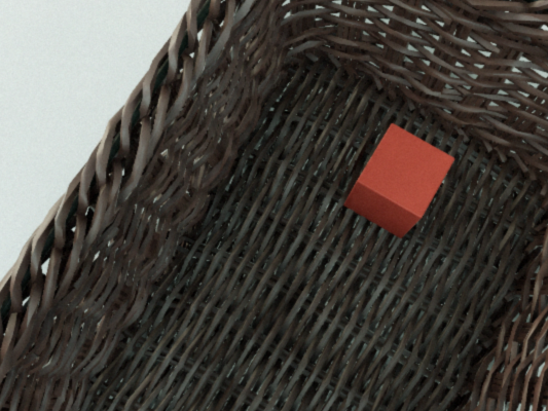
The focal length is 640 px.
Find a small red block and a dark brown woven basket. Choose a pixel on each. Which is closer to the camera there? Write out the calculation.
Small red block: pixel (405, 181), depth ≈ 24.5 cm
Dark brown woven basket: pixel (264, 66), depth ≈ 27.5 cm
Comparison: 24.5 < 27.5
Closer to the camera: small red block
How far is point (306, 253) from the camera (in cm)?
26.8
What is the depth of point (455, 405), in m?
0.271
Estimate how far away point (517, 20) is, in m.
0.238
